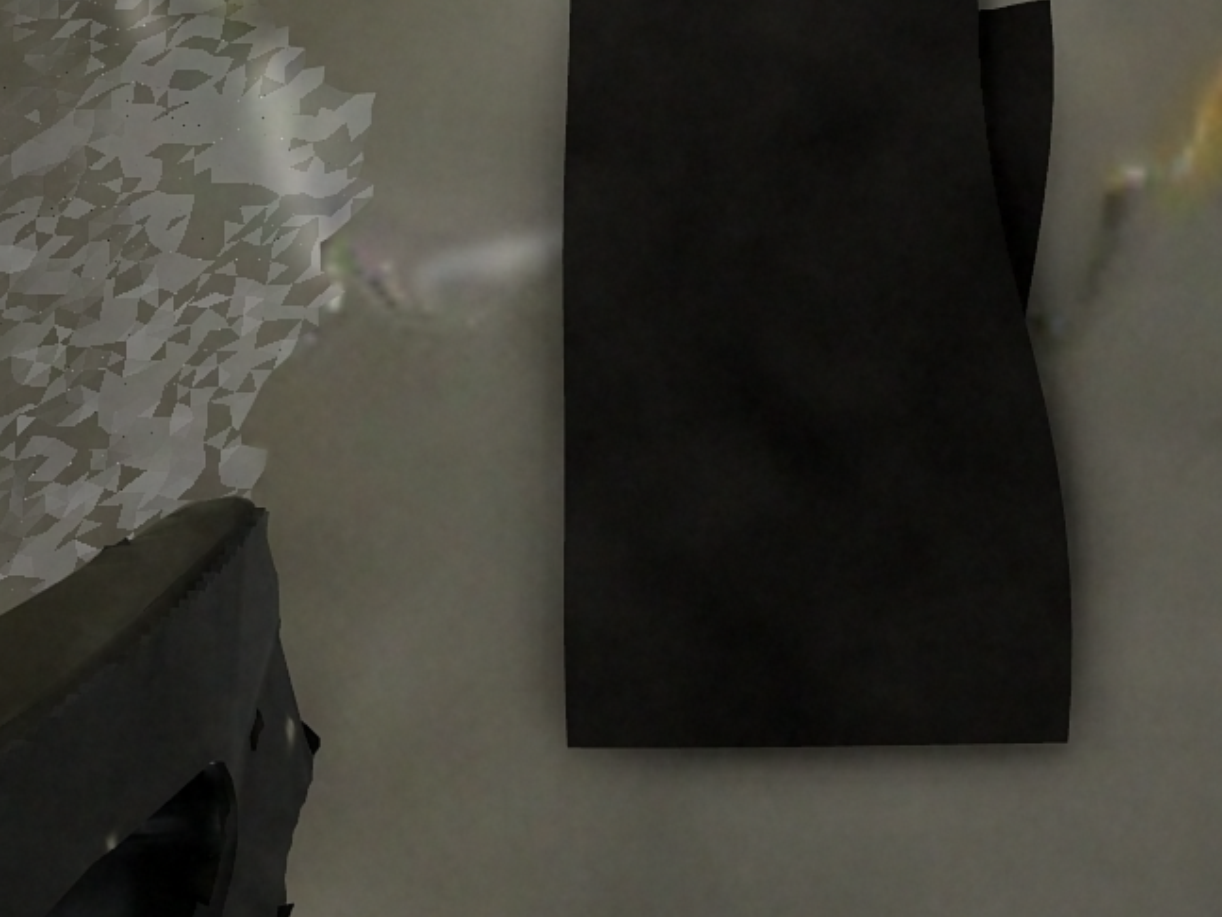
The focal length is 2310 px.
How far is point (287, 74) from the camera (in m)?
0.176
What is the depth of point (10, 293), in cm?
17.4
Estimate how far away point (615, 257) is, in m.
0.169
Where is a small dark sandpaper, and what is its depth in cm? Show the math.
Pixel: (825, 380)
Endpoints: (563, 346), (1031, 341)
Apparent span = sqrt((1031 - 563)^2 + (346 - 341)^2) = 468 px
Real span: about 3.4 cm
Distance from the camera = focal length * real span / apparent span = 2310 * 3.4 / 468 = 16.8 cm
